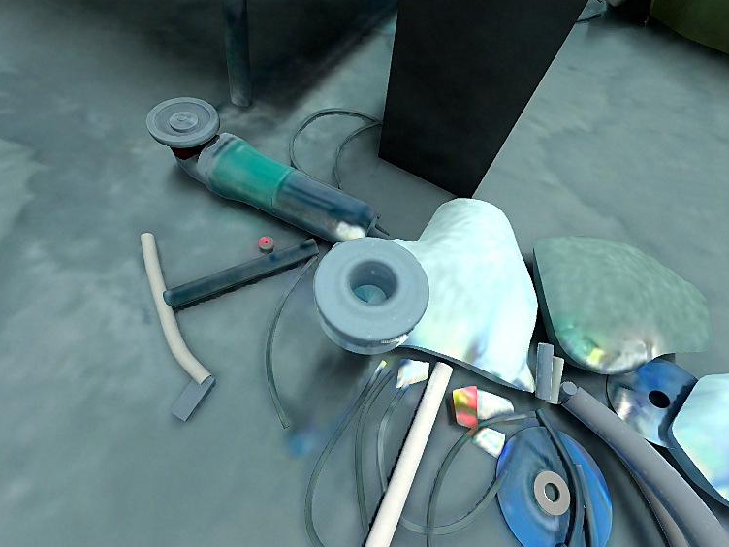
Prompt: Estimate the distance from the camera to point (205, 256). Give it in millimeters.
Response: It's 336 mm away.

Prompt: From this vantage point, how far off is the angle grinder at (193, 131)? Give it in millimeters.
Response: Approximately 316 mm.

Prompt: quick q: the white rod at (386, 514) farther from cam than the blue disc at (526, 448)? (yes/no)
Response: No

Prompt: How far into the scene is the wrapper at (465, 396), counting from the camera? Give it in millimeters.
Response: About 268 mm.

Prompt: Camera-to-point (74, 7) range? Give it in millimeters.
Response: Approximately 500 mm.

Prompt: How far off is point (390, 59) from whoever took this picture? Give it in millimeters.
Response: 514 mm or so.

Prompt: Compare point (559, 450) with point (334, 95): which one is closer to the camera?
Response: Point (559, 450) is closest.

Prompt: How far is point (587, 488) from me, looking through this camera? Give it in millimeters.
Response: Its depth is about 257 mm.

